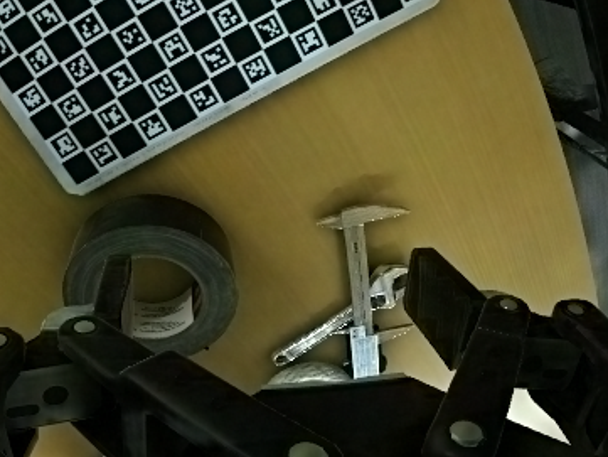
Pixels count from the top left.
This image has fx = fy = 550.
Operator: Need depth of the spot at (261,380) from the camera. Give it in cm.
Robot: 50.4
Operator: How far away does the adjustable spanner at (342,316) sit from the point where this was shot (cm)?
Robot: 47.2
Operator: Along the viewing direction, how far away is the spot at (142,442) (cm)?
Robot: 9.1
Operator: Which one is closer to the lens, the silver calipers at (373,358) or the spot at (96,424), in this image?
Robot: spot at (96,424)
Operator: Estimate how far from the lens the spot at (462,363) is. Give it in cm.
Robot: 10.0
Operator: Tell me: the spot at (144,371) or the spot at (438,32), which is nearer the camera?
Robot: spot at (144,371)
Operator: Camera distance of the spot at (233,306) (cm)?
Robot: 39.2
